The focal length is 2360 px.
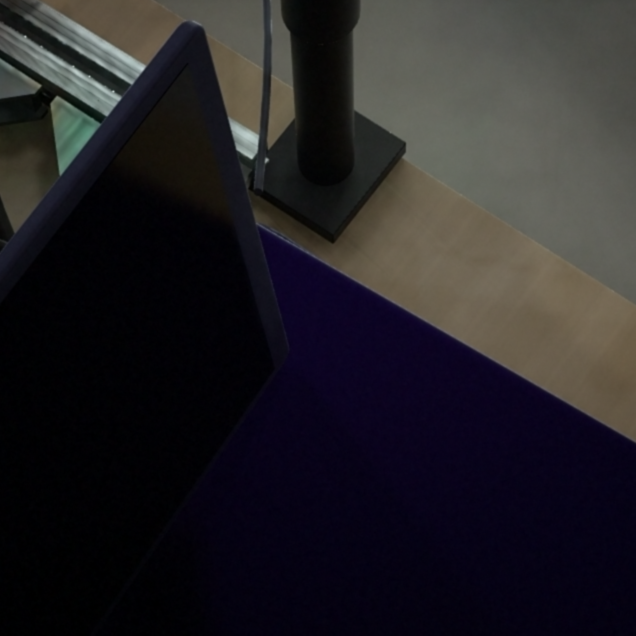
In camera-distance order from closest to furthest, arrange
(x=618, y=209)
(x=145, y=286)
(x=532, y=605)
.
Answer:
(x=145, y=286), (x=532, y=605), (x=618, y=209)

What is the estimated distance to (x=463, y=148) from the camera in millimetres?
2267

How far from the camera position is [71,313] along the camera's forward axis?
0.79 m

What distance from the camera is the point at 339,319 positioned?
1.02 meters

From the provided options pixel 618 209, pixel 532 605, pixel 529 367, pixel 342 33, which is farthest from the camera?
pixel 618 209

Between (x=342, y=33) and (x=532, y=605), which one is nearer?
(x=532, y=605)

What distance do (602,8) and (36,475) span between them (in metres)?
1.58

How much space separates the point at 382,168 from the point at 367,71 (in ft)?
3.33

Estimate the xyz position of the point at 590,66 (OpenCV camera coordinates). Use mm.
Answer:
(266, -245, 2299)

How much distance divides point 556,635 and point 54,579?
21.1 cm

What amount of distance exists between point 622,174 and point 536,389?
127.5 centimetres

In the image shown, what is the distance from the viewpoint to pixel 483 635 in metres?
0.96

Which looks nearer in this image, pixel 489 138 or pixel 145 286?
pixel 145 286

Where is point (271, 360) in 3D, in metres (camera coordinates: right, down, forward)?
(-0.019, 0.018, 0.985)

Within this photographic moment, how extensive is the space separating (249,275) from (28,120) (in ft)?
1.43

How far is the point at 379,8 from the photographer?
232.8 centimetres

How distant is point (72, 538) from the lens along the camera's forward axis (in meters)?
0.89

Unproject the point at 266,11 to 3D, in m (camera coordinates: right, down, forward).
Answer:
(-0.026, -0.157, 1.210)

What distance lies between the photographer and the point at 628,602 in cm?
96.6

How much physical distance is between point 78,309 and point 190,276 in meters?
0.08

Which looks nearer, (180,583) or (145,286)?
(145,286)

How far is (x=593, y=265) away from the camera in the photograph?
221.8 cm

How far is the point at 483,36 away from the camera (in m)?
2.31
